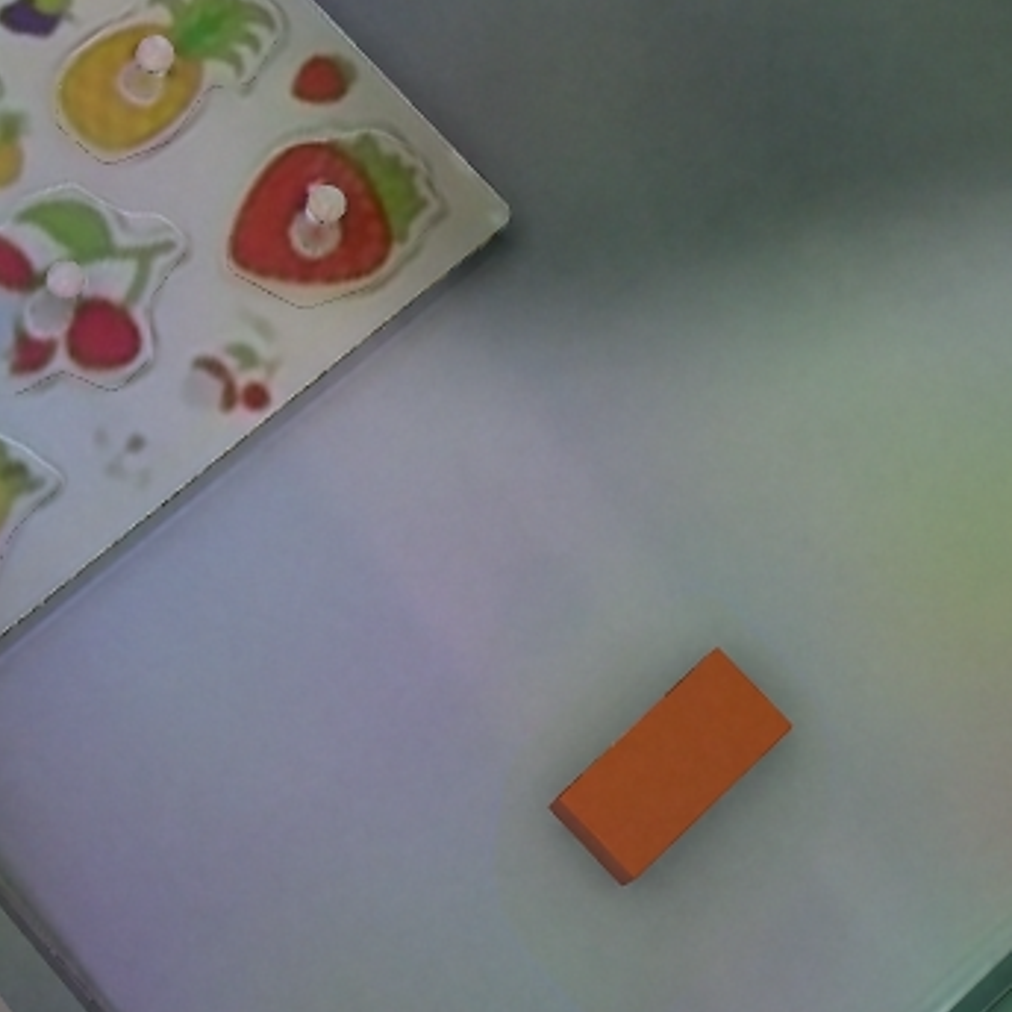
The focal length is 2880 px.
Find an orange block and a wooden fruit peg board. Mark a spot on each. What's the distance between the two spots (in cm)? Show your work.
Orange block: at (669, 742), depth ≈ 73.6 cm
Wooden fruit peg board: at (204, 410), depth ≈ 75.7 cm
Difference across the image ≈ 14.6 cm
Depth difference = 75.7 − 73.6 = 2.1 cm
Straight-line distance = √(difference across the image² + depth difference²) = √(14.6² + 2.1²) = 14.8 cm
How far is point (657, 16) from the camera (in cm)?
81.1
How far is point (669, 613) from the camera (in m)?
0.762
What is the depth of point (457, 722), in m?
0.747
